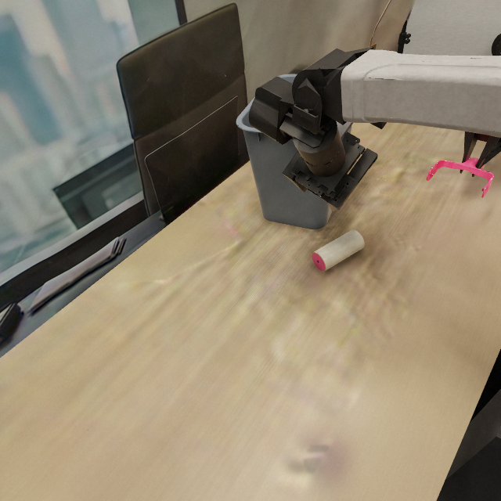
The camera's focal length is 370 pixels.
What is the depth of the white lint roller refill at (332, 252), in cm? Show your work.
Actual span ≈ 10.7 cm
Edge pixels: (314, 264), (361, 236)
Span in the image = √((361 − 314)² + (264 − 236)²) = 55 px
Depth = focal length × actual span / span in the image = 370 × 10.7 / 55 = 72.0 cm
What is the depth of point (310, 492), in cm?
47.8
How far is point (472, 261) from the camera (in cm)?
69.6
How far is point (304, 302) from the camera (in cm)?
68.0
